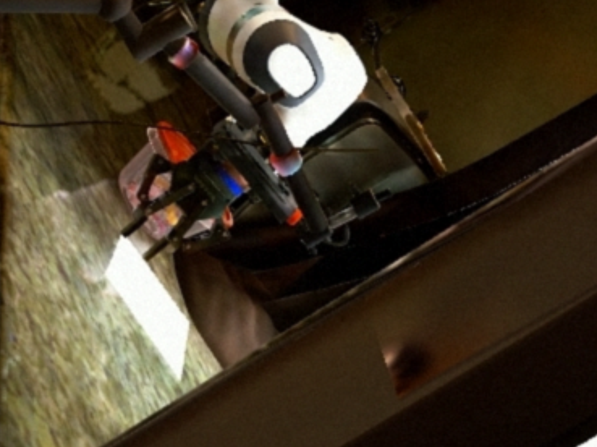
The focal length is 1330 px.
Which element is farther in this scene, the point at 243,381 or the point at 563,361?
the point at 243,381

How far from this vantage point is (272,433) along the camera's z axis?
2.138 feet

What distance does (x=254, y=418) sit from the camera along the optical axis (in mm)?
667

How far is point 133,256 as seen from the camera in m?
1.685

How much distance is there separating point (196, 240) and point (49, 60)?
406 millimetres

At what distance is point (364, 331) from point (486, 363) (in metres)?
0.082

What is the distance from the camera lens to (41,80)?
1779 millimetres

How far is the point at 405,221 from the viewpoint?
1988mm

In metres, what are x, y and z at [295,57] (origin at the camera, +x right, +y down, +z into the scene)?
(-0.004, -0.192, 1.537)

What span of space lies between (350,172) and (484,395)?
1433 millimetres

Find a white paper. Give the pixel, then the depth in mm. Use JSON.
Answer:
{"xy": [125, 280], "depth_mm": 1602}

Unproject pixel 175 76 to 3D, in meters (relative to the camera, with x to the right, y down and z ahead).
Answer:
(-0.244, -0.291, 2.636)

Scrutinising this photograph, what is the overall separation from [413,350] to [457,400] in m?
0.037

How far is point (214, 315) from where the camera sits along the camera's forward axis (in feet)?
5.867

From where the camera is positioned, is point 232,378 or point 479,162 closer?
point 232,378

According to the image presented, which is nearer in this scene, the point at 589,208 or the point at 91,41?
the point at 589,208

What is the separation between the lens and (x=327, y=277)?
193.2 centimetres

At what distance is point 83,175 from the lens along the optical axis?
1702mm
